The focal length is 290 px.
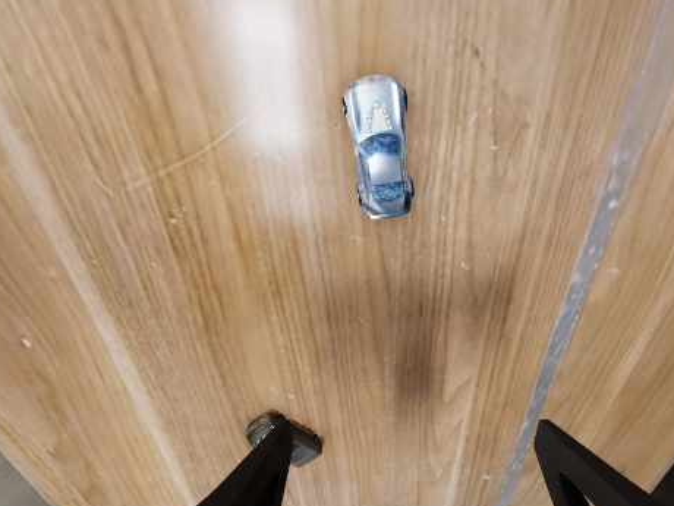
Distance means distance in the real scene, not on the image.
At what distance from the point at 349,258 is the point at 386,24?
0.435 feet

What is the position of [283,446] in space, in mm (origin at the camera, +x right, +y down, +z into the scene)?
(-16, 65, 102)

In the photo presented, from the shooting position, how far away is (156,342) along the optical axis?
0.756ft

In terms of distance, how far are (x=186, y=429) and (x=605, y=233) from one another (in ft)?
1.24

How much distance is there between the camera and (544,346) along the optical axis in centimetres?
23.7

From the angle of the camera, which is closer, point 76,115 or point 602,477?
point 602,477

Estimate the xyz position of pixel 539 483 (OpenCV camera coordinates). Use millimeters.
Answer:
(273, 306, 341)

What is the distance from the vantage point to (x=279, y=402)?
0.26m

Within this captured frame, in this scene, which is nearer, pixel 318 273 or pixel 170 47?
pixel 170 47

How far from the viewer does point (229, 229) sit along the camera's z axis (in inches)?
7.56

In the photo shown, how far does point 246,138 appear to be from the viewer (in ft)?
0.55

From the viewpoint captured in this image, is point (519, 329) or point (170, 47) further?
point (519, 329)

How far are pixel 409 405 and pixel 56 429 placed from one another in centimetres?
28.4

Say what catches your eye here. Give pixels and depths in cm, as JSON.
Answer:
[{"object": "blue grey toy car", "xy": [372, 150], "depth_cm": 15.1}]

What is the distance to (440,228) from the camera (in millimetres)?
188

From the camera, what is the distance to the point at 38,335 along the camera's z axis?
22.7cm

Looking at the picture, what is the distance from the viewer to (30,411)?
25.8cm

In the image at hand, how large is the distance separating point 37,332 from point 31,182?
10.4 cm
